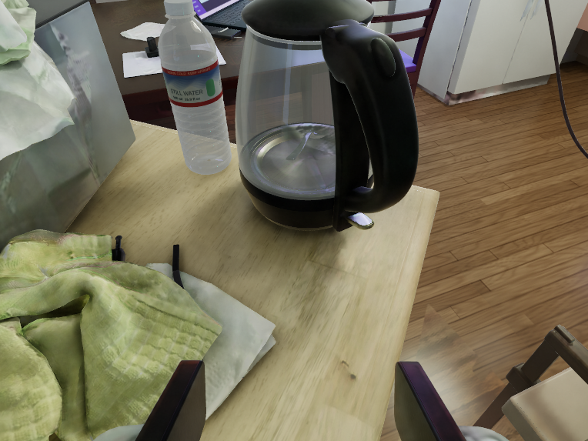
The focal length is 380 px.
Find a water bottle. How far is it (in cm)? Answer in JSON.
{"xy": [182, 77], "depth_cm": 41.0}
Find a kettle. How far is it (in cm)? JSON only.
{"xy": [322, 47], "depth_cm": 29.7}
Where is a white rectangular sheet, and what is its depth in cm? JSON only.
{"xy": [142, 68], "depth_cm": 114.7}
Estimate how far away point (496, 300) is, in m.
1.436
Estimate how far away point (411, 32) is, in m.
1.791
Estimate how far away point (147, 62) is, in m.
1.178
